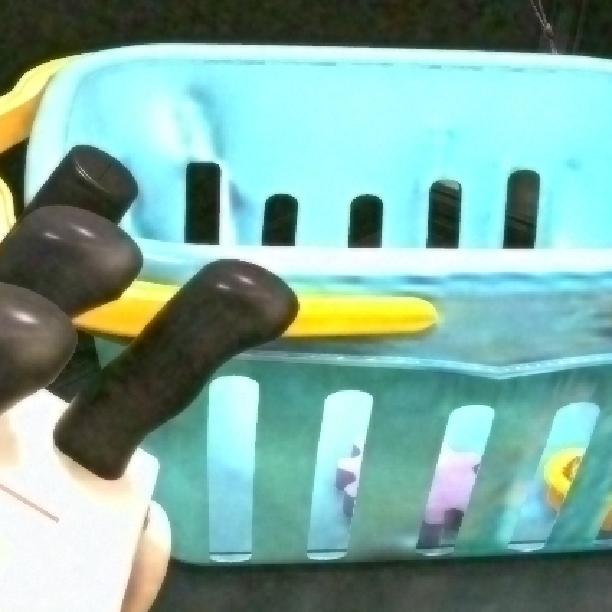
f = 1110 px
Where along the depth axis is the toy knife @ [203, 326], counting from the camera? Reply in plain English.
202 mm, roughly.
Where along the depth axis is the surface at [475, 150], counting from the camera? Reply in plain English.
441 mm, roughly.
Where along the depth axis is the surface at [464, 484], counting from the camera? Reply in plain English.
384 mm, roughly.
